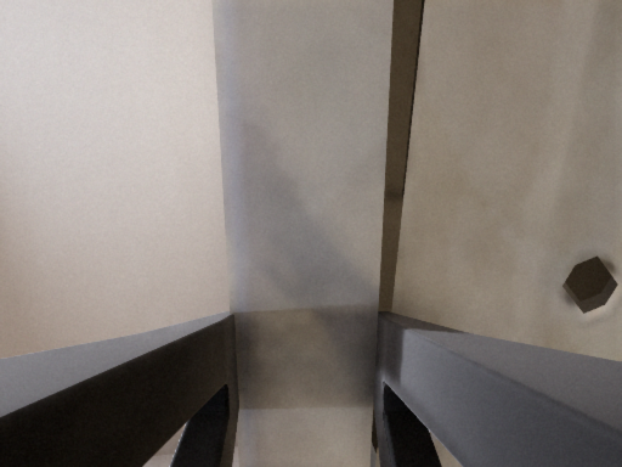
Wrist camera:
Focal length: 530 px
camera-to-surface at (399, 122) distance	28cm
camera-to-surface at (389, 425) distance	8cm
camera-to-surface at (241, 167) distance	8cm
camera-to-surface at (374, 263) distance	9cm
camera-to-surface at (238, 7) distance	7cm
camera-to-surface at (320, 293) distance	9cm
